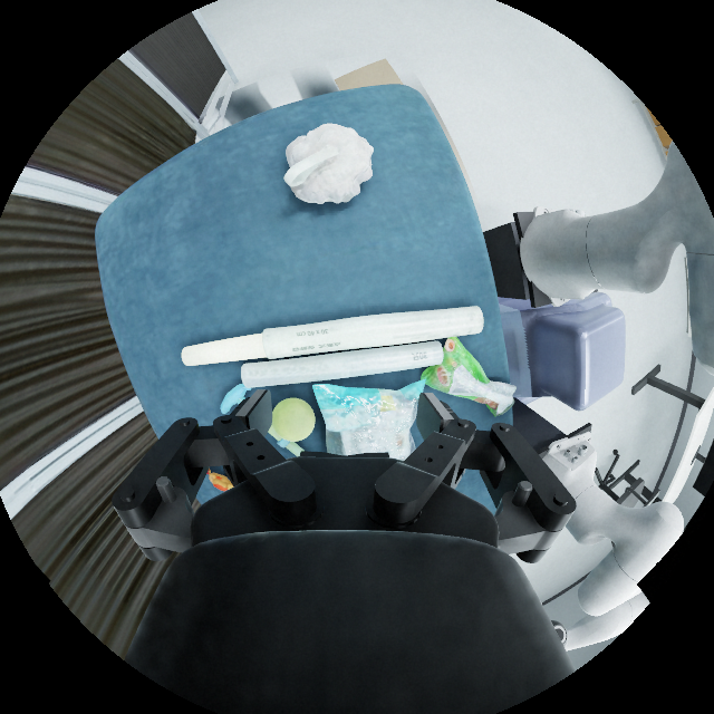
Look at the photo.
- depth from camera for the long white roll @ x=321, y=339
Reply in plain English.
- Relative to the camera, the long white roll @ x=321, y=339 sits at a depth of 0.361 meters.
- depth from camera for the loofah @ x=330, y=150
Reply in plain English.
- Relative to the camera, the loofah @ x=330, y=150 sits at a depth of 0.252 meters.
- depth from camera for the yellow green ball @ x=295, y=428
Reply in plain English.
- Relative to the camera, the yellow green ball @ x=295, y=428 sits at a depth of 0.359 meters.
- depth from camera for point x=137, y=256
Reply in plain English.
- Relative to the camera, point x=137, y=256 sits at a depth of 0.341 meters.
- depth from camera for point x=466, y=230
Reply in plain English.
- Relative to the camera, point x=466, y=230 sits at a depth of 0.361 meters.
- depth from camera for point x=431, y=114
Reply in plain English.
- Relative to the camera, point x=431, y=114 sits at a depth of 0.304 meters.
